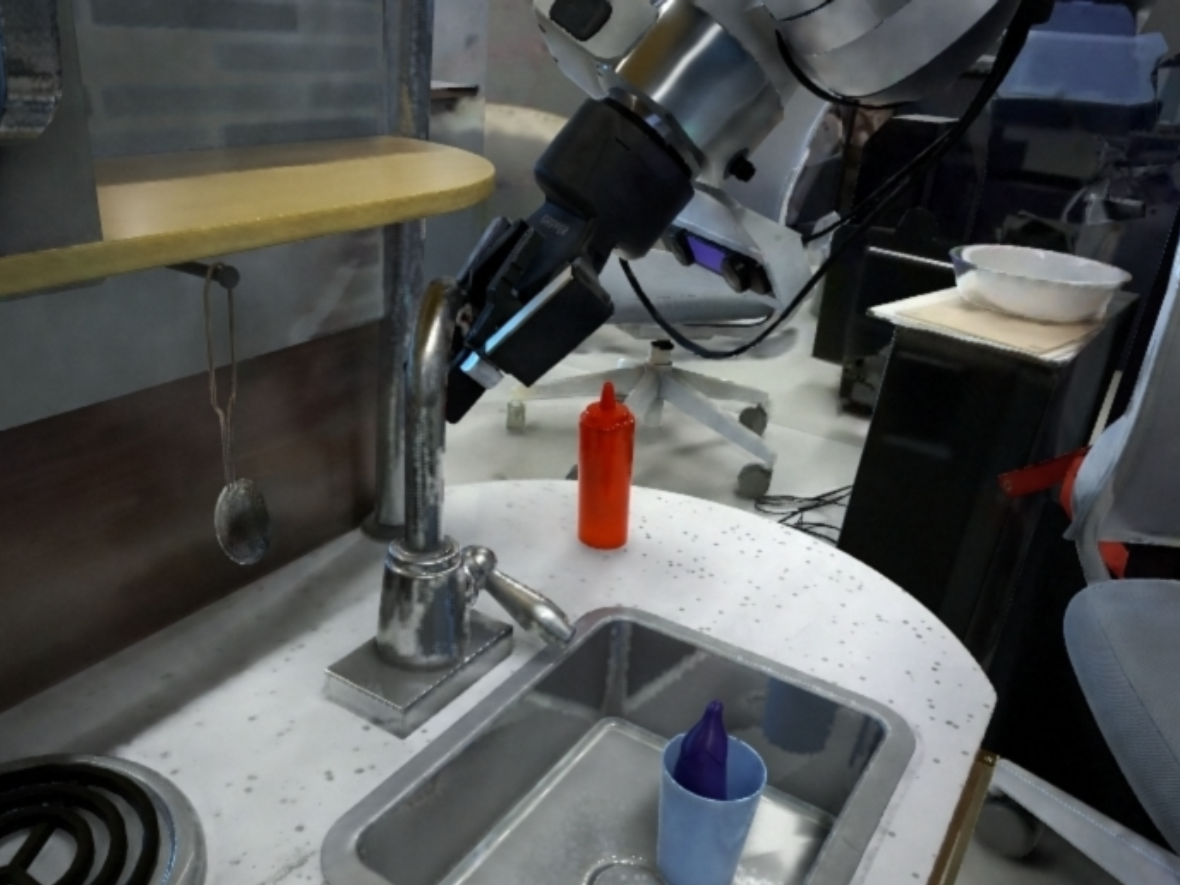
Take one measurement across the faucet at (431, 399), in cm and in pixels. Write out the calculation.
Physical span ≈ 12.8 cm
Endpoints: (409, 548), (451, 276)
Apparent span = √((451 − 409)² + (548 − 276)²) = 275 px
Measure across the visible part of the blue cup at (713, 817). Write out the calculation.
Physical span ≈ 4.3 cm
Endpoints: (658, 813), (752, 820)
Apparent span = √((752 − 658)² + (820 − 813)²) = 94 px
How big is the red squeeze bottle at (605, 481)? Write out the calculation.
Physical span ≈ 11.0 cm
Endpoints: (604, 550), (607, 382)
Apparent span = √((607 − 604)² + (550 − 382)²) = 168 px
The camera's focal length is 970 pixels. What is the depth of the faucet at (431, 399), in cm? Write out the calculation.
Depth = focal length × physical span / apparent span = 970 × 12.8 / 275 = 45.1 cm
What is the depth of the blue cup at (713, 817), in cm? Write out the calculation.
Depth = focal length × physical span / apparent span = 970 × 4.3 / 94 = 44.4 cm
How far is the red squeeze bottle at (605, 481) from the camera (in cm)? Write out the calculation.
Depth = focal length × physical span / apparent span = 970 × 11.0 / 168 = 63.5 cm
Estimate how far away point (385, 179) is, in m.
0.378
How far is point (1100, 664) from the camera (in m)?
0.732
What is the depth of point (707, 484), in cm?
208.0
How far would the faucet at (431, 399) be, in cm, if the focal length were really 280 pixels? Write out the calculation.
Depth = focal length × physical span / apparent span = 280 × 12.8 / 275 = 13.0 cm
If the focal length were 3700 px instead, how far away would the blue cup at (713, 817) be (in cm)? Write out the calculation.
Depth = focal length × physical span / apparent span = 3700 × 4.3 / 94 = 169.3 cm
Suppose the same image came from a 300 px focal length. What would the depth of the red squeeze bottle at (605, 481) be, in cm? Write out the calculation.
Depth = focal length × physical span / apparent span = 300 × 11.0 / 168 = 19.6 cm
